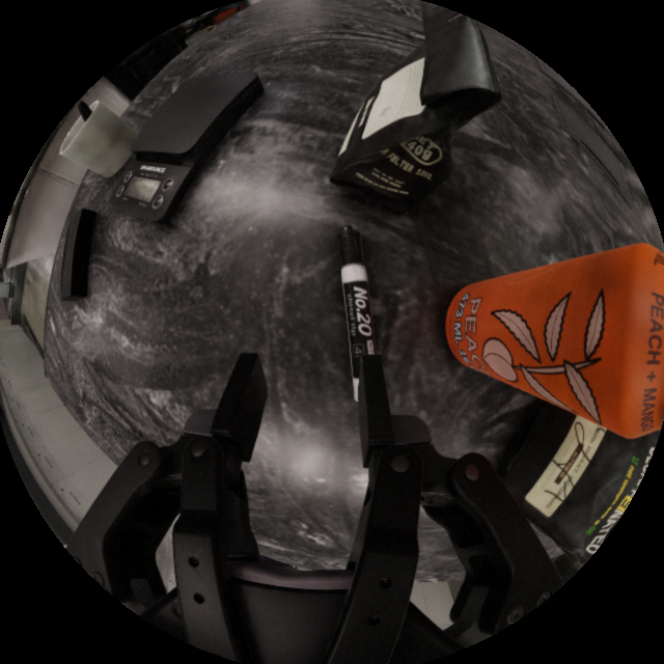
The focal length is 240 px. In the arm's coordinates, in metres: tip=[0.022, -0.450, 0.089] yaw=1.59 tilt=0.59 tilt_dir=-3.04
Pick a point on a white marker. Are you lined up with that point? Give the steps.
White marker: pixel (357, 333)
Going straight down, the gripper lands at: (325, 347)
Gap right in the image: about 0.022 m
Gap up in the image: about 0.012 m
Image right, in the arm's axes = (cos(yaw), sin(yaw)) = (cos(1.59), sin(1.59)) = (-0.019, 1.000)
Image up, in the arm's axes = (-sin(yaw), cos(yaw)) = (-1.000, -0.019)
Move = gap right * image right + gap up * image up = 0.022 * (-0.019, 1.000) + 0.012 * (-1.000, -0.019) = (-0.012, 0.022) m
Target = tip + move = (0.022, -0.450) + (-0.012, 0.022) = (0.010, -0.428) m
Distance to move = sqrt((-0.012)^2 + 0.022^2) = 0.025 m
Lined up (within 0.02 m)? 0.025 >= 0.02, so no
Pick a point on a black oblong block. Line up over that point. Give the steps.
Black oblong block: pixel (77, 289)
Going straight down, the gripper lands at: (325, 347)
Gap right in the image: about -0.311 m
Gap up in the image: about 0.064 m
Image right, in the arm's axes = (cos(yaw), sin(yaw)) = (cos(1.59), sin(1.59)) = (-0.019, 1.000)
Image up, in the arm's axes = (-sin(yaw), cos(yaw)) = (-1.000, -0.019)
Move = gap right * image right + gap up * image up = -0.311 * (-0.019, 1.000) + 0.064 * (-1.000, -0.019) = (-0.058, -0.312) m
Target = tip + move = (0.022, -0.450) + (-0.058, -0.312) = (-0.036, -0.762) m
Distance to move = sqrt((-0.058)^2 + (-0.312)^2) = 0.317 m
Lined up before the move (within 0.02 m)? 0.317 >= 0.02, so no
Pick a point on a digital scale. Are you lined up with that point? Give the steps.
Digital scale: pixel (150, 183)
Going straight down, the gripper lands at: (325, 347)
Gap right in the image: about -0.182 m
Gap up in the image: about 0.166 m
Image right, in the arm's axes = (cos(yaw), sin(yaw)) = (cos(1.59), sin(1.59)) = (-0.019, 1.000)
Image up, in the arm's axes = (-sin(yaw), cos(yaw)) = (-1.000, -0.019)
Move = gap right * image right + gap up * image up = -0.182 * (-0.019, 1.000) + 0.166 * (-1.000, -0.019) = (-0.163, -0.185) m
Target = tip + move = (0.022, -0.450) + (-0.163, -0.185) = (-0.141, -0.635) m
Distance to move = sqrt((-0.163)^2 + (-0.185)^2) = 0.247 m
Lined up (within 0.02 m)? 0.247 >= 0.02, so no
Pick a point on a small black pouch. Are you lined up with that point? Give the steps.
Small black pouch: pixel (379, 168)
Going straight down, the gripper lands at: (325, 347)
Gap right in the image: about 0.037 m
Gap up in the image: about 0.120 m
Image right, in the arm's axes = (cos(yaw), sin(yaw)) = (cos(1.59), sin(1.59)) = (-0.019, 1.000)
Image up, in the arm's axes = (-sin(yaw), cos(yaw)) = (-1.000, -0.019)
Move = gap right * image right + gap up * image up = 0.037 * (-0.019, 1.000) + 0.120 * (-1.000, -0.019) = (-0.121, 0.035) m
Target = tip + move = (0.022, -0.450) + (-0.121, 0.035) = (-0.099, -0.415) m
Distance to move = sqrt((-0.121)^2 + 0.035^2) = 0.126 m
Lined up (within 0.02 m)? 0.126 >= 0.02, so no
